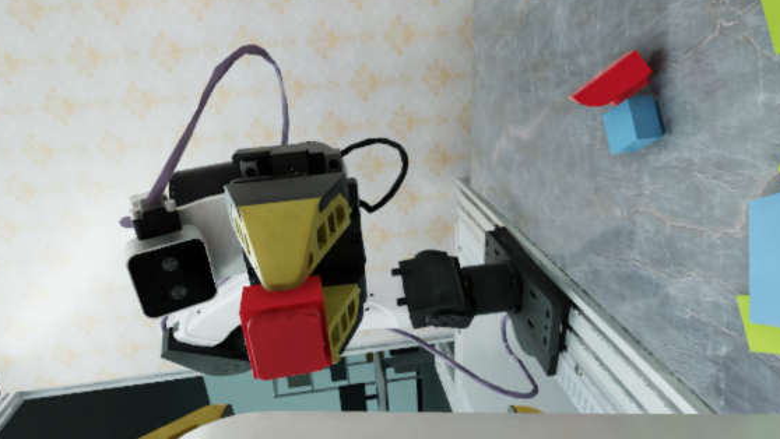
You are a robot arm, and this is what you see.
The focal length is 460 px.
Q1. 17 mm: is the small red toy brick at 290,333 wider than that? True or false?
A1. true

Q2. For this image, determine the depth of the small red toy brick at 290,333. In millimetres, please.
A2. Maybe 171 mm.

